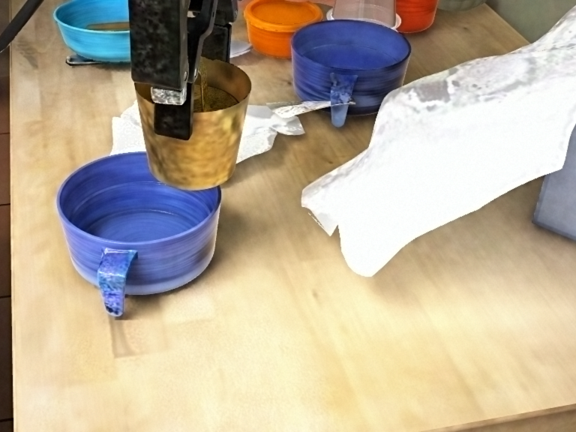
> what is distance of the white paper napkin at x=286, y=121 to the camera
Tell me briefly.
Estimated at 76.3 cm.
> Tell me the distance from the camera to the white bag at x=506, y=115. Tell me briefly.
Roughly 53.2 cm from the viewpoint.
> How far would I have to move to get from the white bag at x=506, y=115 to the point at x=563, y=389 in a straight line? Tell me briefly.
roughly 16.8 cm
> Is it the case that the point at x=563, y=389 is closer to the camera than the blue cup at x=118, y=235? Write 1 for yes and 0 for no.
1
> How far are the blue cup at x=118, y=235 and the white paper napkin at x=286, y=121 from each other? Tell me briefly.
Roughly 21.1 cm.
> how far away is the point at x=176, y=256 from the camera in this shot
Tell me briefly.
55.4 cm from the camera.
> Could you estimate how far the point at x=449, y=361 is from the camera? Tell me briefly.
Roughly 53.7 cm.
